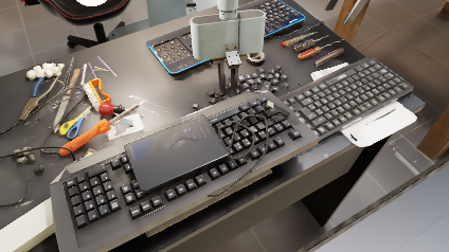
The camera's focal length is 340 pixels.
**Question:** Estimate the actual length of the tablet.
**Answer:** around 6.6 in

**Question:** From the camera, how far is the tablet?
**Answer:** around 24.6 in

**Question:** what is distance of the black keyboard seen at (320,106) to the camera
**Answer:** around 31.1 in

